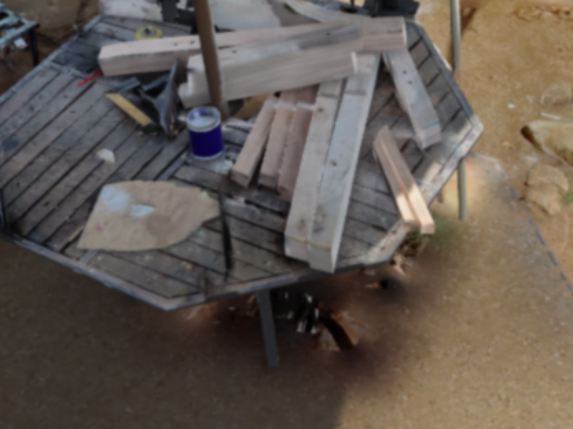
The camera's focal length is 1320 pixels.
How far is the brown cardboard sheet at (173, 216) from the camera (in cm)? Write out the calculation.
Real span ≈ 40.4 cm
Edges: (89, 216), (219, 216)
Span in the image = 219 - 89 = 130 px
Depth = focal length × real span / span in the image = 1320 × 40.4 / 130 = 410.2 cm
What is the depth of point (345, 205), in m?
3.879
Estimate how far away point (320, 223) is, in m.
3.728
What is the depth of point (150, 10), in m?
4.814
